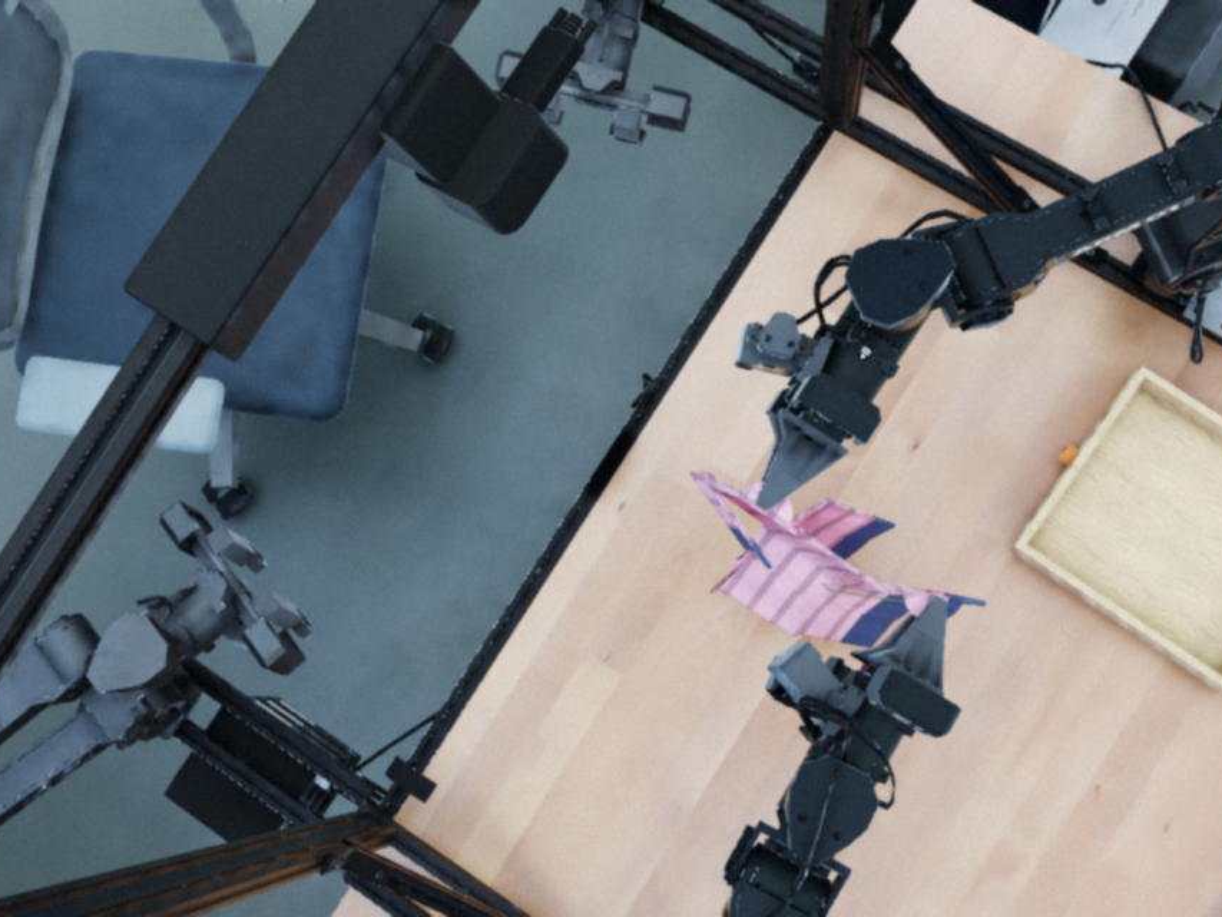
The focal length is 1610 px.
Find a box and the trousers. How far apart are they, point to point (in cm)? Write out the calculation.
Box: at (1155, 457), depth ~ 158.4 cm
Trousers: at (792, 575), depth ~ 145.6 cm
Difference across the image ~ 39.2 cm
Depth difference = 158.4 - 145.6 = 12.8 cm
Distance = sqrt(difference across the image**2 + depth difference**2) = sqrt(39.2**2 + 12.8**2) = 41.2 cm
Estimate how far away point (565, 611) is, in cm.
165.0
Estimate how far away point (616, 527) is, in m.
1.66
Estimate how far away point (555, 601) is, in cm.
165.3
